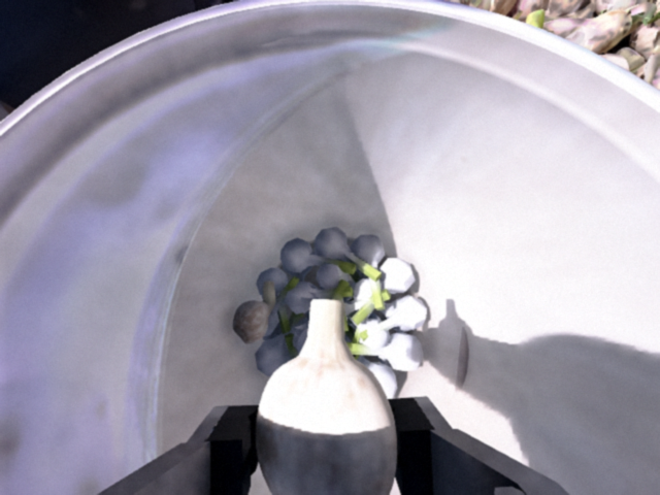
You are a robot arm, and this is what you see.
distance from camera to the white garlic bulb at (351, 434) (m): 0.056
the spot at pixel (576, 180) or the spot at pixel (113, 425) nearer camera: spot at pixel (576, 180)
depth at the spot at pixel (267, 210) (m): 0.216
foreground pick, the spot at pixel (90, 455) vs the spot at pixel (329, 330): spot at pixel (329, 330)
range to the spot at pixel (24, 453) (m): 0.097
distance from camera to the spot at pixel (530, 32) (m): 0.069
distance from the white garlic bulb at (351, 434) to the spot at pixel (113, 425) (m): 0.161
spatial distance the spot at pixel (576, 180) to the spot at pixel (90, 455) (m): 0.262
